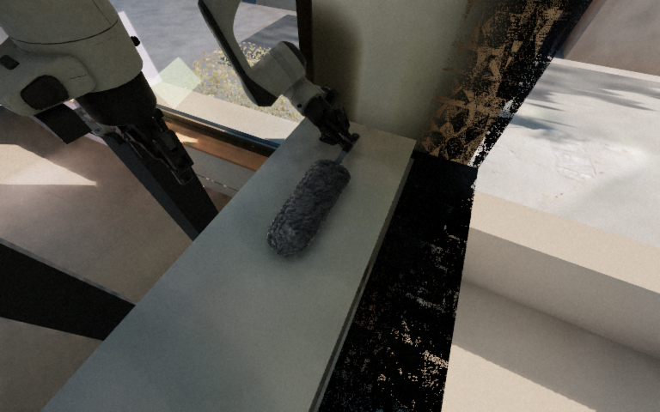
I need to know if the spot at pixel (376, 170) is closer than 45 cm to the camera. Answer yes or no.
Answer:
No
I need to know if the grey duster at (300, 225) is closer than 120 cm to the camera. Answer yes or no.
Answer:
Yes
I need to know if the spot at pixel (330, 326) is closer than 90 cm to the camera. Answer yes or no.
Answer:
Yes
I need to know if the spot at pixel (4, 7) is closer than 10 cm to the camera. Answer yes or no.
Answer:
No
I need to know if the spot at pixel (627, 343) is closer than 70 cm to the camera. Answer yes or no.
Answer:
No
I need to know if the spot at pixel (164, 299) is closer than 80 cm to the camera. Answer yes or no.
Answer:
Yes
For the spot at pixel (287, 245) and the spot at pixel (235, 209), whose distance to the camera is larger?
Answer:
spot at pixel (235, 209)
